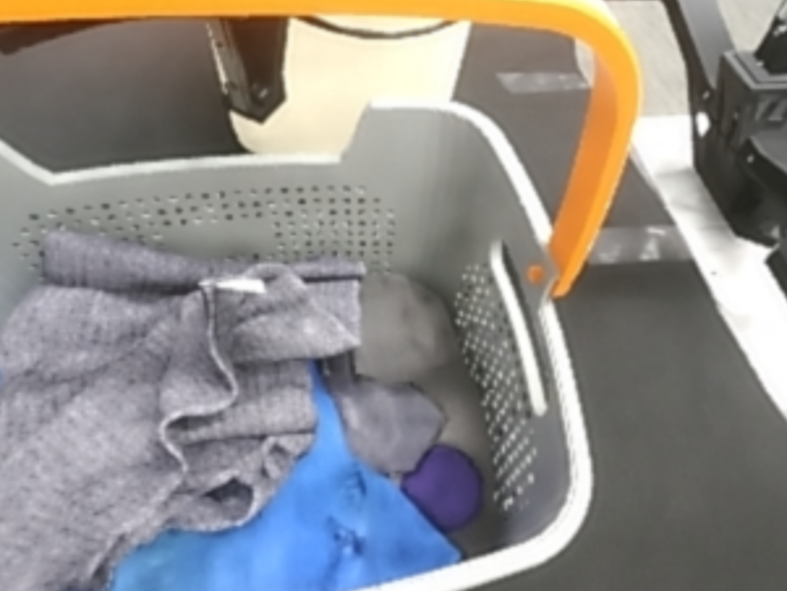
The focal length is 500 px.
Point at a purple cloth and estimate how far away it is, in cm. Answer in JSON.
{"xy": [461, 495], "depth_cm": 32.6}
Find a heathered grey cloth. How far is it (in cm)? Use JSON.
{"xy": [74, 435], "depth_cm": 25.0}
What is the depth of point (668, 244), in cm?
51.7
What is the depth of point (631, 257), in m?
0.505
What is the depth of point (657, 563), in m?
0.359
